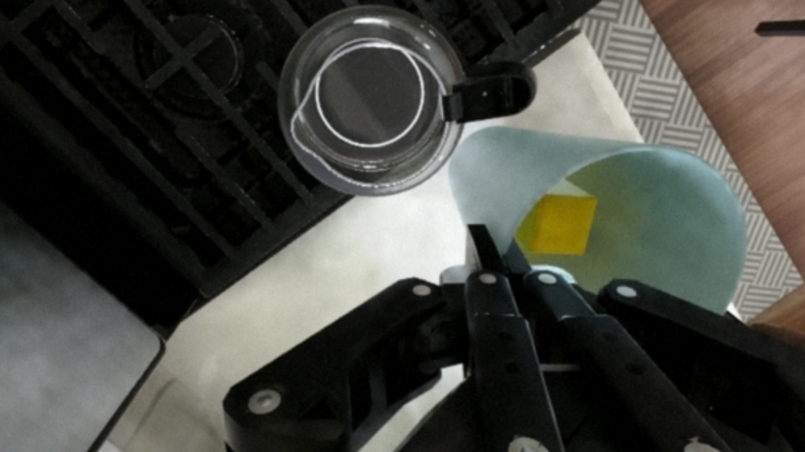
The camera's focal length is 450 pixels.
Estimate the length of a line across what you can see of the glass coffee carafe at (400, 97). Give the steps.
Real span: about 13.5 cm
Opposite edges: (357, 195), (433, 27)
Apparent span = sqrt((433 - 357)^2 + (195 - 27)^2) = 184 px
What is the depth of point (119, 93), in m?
0.475
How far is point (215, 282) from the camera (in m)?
0.483
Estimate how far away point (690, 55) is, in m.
1.423
